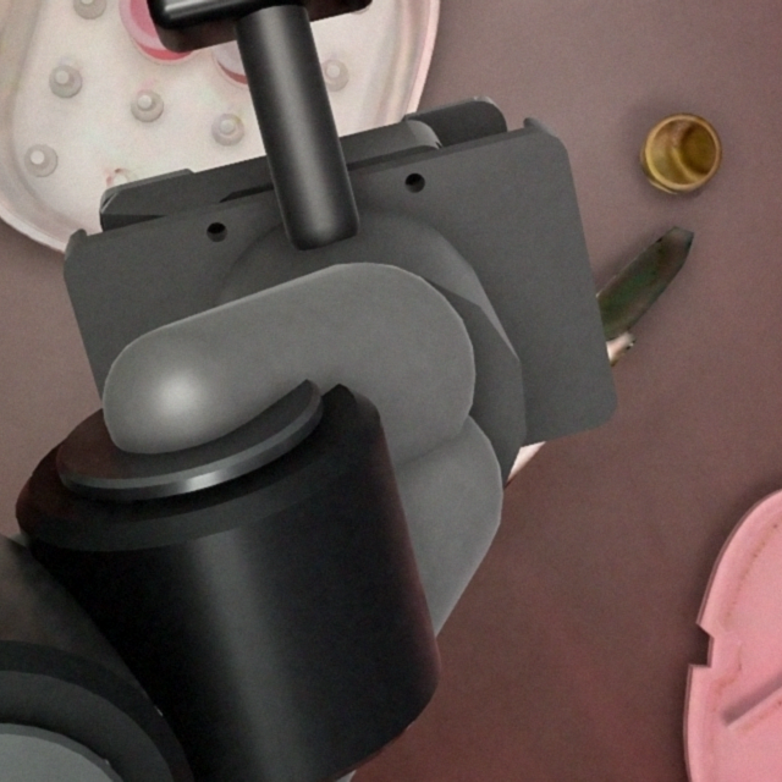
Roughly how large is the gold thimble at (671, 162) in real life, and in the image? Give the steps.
Real span: about 2.3 cm
Opposite edges: (651, 183), (710, 124)
Span in the image = sqrt((710 - 651)^2 + (183 - 124)^2) = 83 px
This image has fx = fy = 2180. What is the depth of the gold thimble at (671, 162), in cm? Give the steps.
Distance = focal length * real span / span in the image = 2180 * 2.3 / 83 = 60.4 cm
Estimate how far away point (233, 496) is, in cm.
31.5
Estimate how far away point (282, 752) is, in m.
0.33
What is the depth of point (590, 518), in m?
0.61
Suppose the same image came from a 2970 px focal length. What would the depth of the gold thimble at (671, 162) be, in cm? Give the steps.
Distance = focal length * real span / span in the image = 2970 * 2.3 / 83 = 82.3 cm
